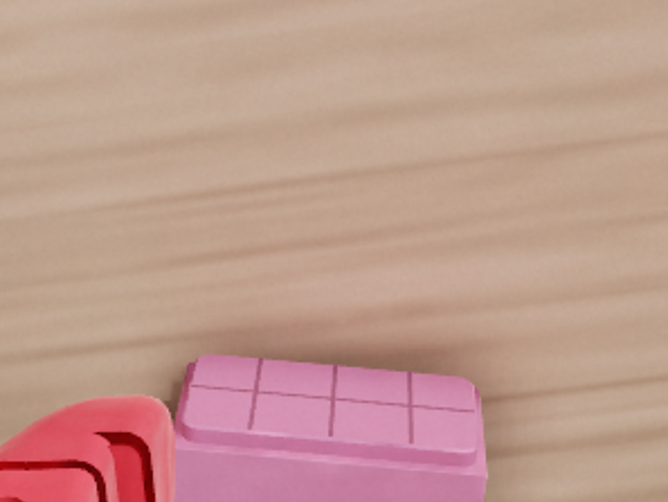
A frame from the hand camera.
What's the length of the vector from the pink toy brick located at (268,433) to pixel (531,187), in cm? Reply in plain English.

approx 3.6 cm

Does the camera see the pink toy brick located at (268,433) at a greater distance than pixel (154,455)?

Yep

Now find how far pixel (365,424) is from pixel (300,187). I need it in cm. Reply in plain English.

About 2.4 cm, straight-line.

How far from the camera would you say pixel (392,244) is, in cm? Reply in plain English.

15.2 cm, roughly.

depth of pixel (329,433)
I need it in cm. Reply in plain English.

I'd say 14.5 cm.

How far does pixel (531,187) lie from the point of view of this shot, in cm? Reply in plain English.

Approximately 14.9 cm.

